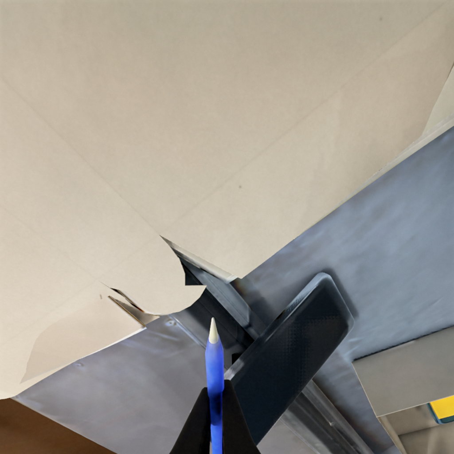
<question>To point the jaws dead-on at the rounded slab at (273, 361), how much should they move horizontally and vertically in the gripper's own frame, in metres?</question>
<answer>0.047 m right and 0.081 m down</answer>
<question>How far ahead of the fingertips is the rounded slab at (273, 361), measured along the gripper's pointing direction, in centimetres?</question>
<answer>around 10.5 cm</answer>
